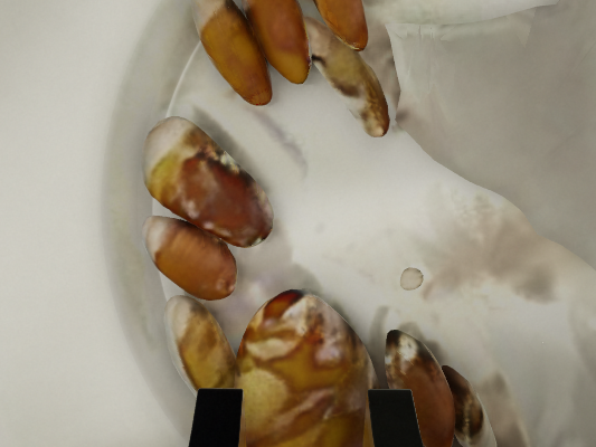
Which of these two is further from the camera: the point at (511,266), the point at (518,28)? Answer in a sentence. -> It's the point at (511,266).
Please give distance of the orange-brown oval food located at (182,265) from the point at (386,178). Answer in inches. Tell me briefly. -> 1.9 in
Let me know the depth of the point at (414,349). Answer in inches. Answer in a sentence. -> It's roughly 5.6 in from the lens.
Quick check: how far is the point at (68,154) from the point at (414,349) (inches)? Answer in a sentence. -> It's about 3.2 in.
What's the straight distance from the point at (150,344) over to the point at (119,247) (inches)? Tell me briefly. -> Around 0.8 in, point to point.
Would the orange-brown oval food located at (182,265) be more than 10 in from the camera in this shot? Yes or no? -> No.
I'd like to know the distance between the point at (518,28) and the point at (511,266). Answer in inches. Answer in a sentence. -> It's about 2.0 in.
